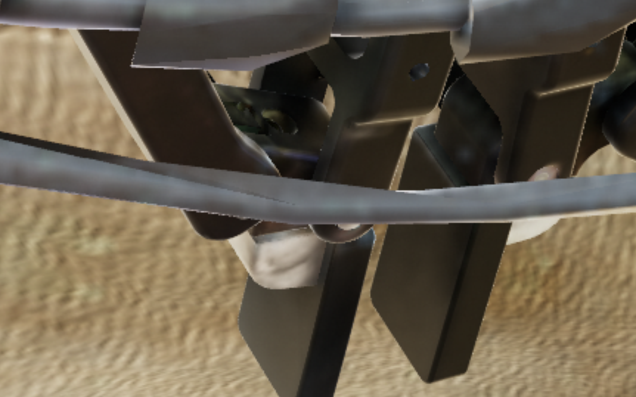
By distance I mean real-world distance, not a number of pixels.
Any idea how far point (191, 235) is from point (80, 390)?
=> It's about 43 mm.
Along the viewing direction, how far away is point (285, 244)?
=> 430 mm from the camera.
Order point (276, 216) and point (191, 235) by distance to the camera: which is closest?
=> Point (276, 216) is nearer.
